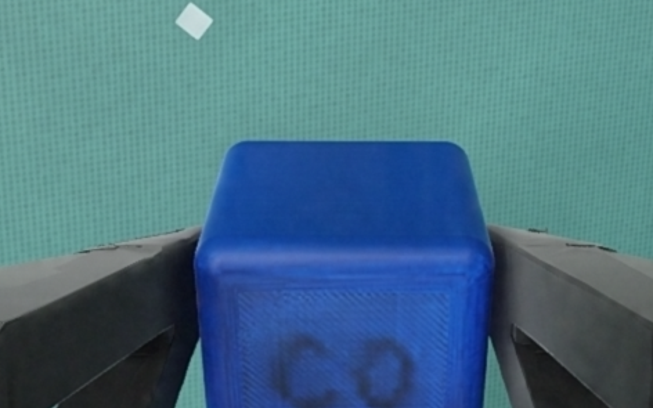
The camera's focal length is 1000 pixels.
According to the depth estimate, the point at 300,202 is 14.3 centimeters from the camera.
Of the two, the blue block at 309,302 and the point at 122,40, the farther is the point at 122,40.
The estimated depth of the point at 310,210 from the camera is 14.0 centimeters.
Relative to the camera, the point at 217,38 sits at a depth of 23.6 centimeters.
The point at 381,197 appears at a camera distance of 14.4 centimeters.
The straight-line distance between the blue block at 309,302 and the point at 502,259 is 2.8 centimeters.
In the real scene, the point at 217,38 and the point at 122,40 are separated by 2.2 centimeters, point to point.
